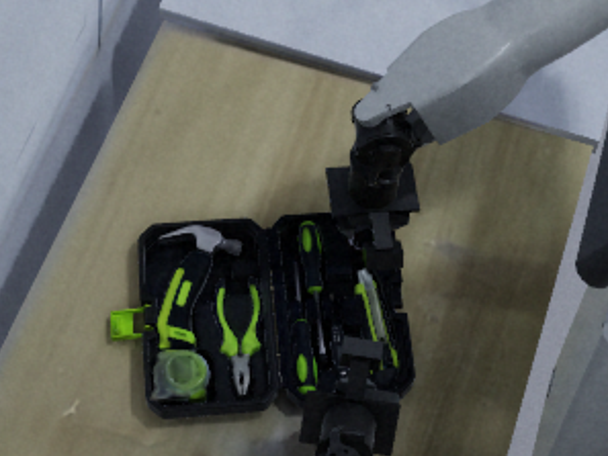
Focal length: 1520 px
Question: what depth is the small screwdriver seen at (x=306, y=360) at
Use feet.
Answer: 6

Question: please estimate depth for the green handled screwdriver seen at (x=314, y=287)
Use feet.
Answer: 6

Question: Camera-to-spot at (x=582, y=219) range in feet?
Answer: 9

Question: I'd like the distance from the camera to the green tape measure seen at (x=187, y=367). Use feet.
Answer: 6

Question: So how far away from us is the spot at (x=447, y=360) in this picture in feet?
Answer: 6

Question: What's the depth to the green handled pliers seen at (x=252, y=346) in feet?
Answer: 6

